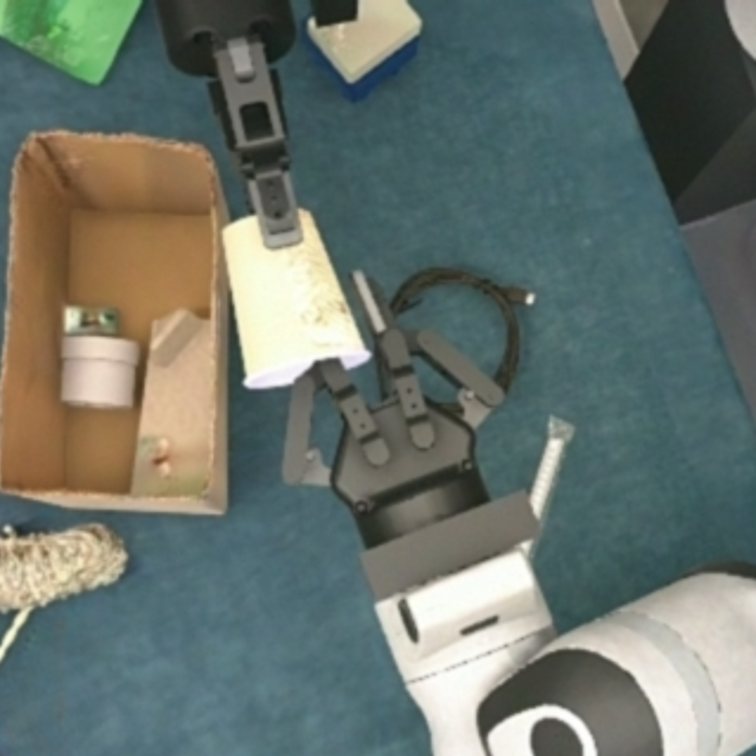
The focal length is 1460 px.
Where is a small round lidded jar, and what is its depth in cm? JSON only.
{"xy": [79, 373], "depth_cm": 103.2}
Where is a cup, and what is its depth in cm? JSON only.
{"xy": [278, 332], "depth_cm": 77.7}
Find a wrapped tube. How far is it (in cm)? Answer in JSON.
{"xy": [543, 491], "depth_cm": 110.8}
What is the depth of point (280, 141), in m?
0.76
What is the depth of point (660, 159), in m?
1.46
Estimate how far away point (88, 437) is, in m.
1.08
